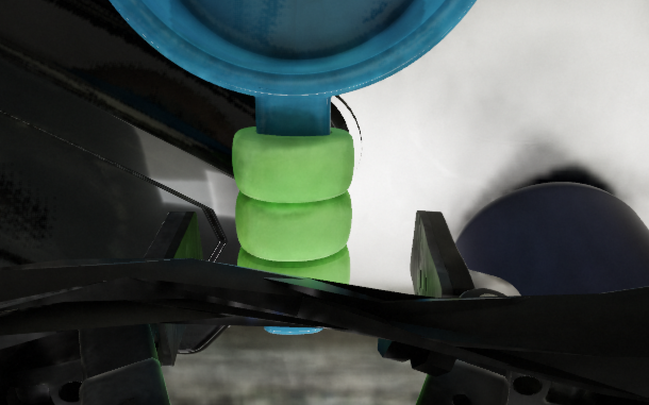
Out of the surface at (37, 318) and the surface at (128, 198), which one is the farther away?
The surface at (128, 198)
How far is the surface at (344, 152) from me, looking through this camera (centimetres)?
14.1 centimetres
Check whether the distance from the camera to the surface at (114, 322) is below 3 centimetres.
No
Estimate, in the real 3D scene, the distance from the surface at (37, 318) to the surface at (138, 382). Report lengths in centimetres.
1.8 centimetres
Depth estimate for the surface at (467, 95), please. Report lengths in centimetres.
20.5 centimetres
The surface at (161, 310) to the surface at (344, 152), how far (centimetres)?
8.1 centimetres
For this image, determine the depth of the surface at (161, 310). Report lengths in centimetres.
7.2 centimetres
